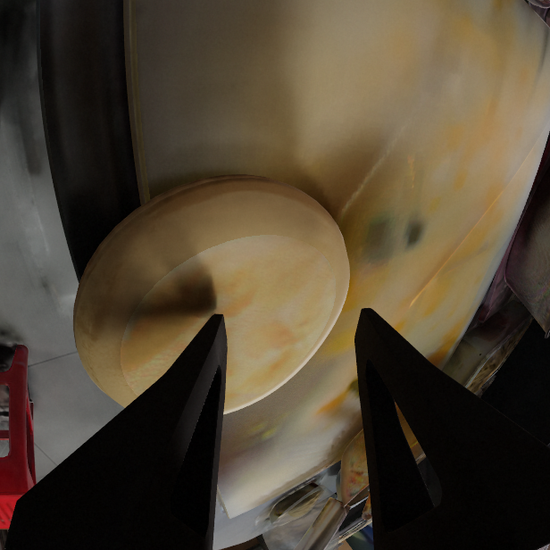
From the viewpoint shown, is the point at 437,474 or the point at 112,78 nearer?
the point at 437,474

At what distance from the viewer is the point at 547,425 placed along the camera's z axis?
607mm

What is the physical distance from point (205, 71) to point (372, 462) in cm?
11.9

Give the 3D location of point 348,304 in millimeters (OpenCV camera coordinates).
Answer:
(44, 18, 198)

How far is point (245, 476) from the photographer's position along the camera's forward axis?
0.936 feet

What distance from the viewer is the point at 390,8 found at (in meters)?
0.10

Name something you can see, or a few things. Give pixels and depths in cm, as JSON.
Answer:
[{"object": "dark metal container", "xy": [548, 291], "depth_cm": 30.6}, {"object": "metal pan", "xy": [316, 546], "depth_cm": 32.9}]

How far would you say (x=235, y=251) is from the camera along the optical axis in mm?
100

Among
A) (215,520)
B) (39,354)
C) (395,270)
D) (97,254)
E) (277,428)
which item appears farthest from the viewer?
(39,354)

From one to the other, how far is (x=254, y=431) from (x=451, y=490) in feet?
0.71

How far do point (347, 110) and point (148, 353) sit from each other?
4.46 inches

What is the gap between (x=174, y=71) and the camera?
81 millimetres

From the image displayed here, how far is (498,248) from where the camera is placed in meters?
0.30

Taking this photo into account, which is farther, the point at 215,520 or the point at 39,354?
the point at 39,354

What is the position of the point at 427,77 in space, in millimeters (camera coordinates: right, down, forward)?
(69, -90, 125)

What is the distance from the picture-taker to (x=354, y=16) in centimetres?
9.4

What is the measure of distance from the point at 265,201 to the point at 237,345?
0.06 metres

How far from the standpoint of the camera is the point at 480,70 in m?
0.14
